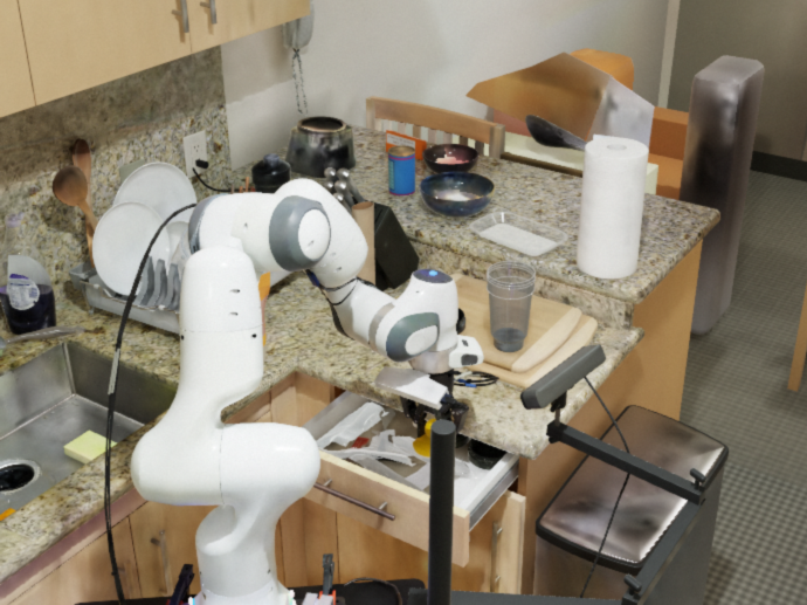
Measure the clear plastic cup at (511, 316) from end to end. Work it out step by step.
Actual size ≈ 18.8 cm
Edge pixels: (511, 260), (511, 351)
Size in pixels = 351 - 260 = 91 px
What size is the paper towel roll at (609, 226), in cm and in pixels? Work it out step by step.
Actual size ≈ 30.8 cm
Edge pixels: (604, 278), (618, 136)
Size in pixels = sqrt((618 - 604)^2 + (278 - 136)^2) = 143 px
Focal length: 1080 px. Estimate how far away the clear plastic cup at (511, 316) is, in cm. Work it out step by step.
Depth = focal length * actual size / size in pixels = 1080 * 18.8 / 91 = 223.1 cm
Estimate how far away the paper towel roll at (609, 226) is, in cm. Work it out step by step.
Depth = focal length * actual size / size in pixels = 1080 * 30.8 / 143 = 232.6 cm
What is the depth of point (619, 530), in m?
2.12
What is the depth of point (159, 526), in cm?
208.3
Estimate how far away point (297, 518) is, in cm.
250.5
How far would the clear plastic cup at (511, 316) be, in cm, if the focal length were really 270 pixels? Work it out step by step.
Depth = focal length * actual size / size in pixels = 270 * 18.8 / 91 = 55.8 cm
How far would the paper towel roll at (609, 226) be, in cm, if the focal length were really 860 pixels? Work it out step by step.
Depth = focal length * actual size / size in pixels = 860 * 30.8 / 143 = 185.2 cm
